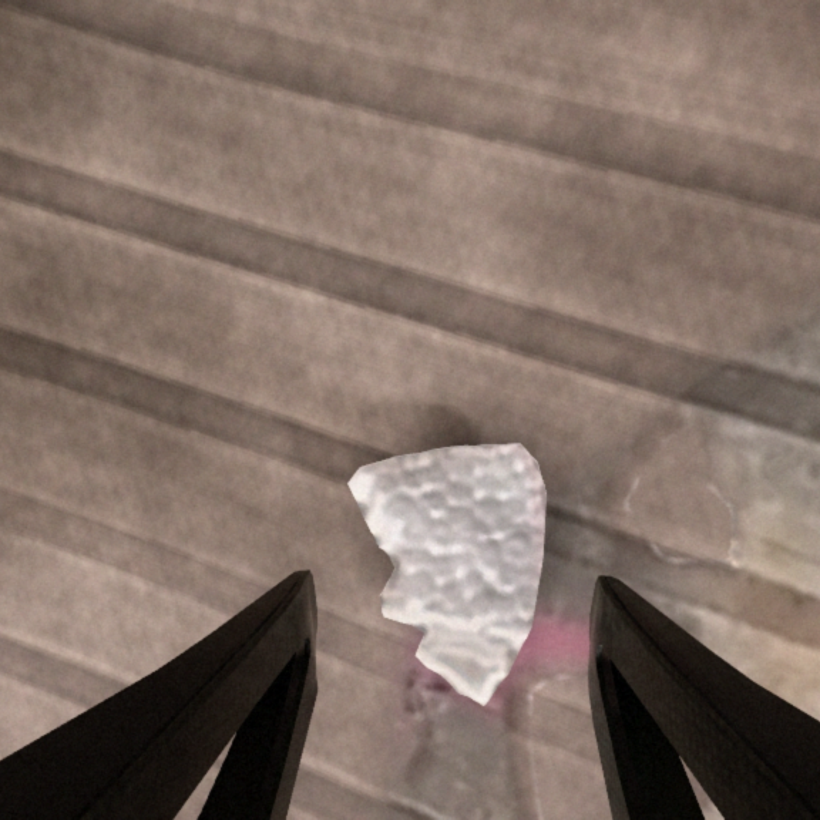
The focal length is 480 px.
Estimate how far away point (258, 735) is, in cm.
7.6
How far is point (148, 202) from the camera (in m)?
0.122
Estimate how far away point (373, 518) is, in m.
0.100
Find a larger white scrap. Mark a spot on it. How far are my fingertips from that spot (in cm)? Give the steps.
Where the fingertips would meet: at (450, 603), depth ~ 9.3 cm
Larger white scrap: at (477, 537), depth ~ 10.2 cm
Forward = object depth - fingertip depth = 10.2 - 9.3 = 0.9 cm
Right of the fingertips ~ 0.6 cm
Down from the fingertips ~ -1.0 cm
Straight-line distance = sqrt(forward**2 + right**2 + down**2) = sqrt(0.9**2 + 0.6**2 + (-1.0)**2) = 1.5 cm
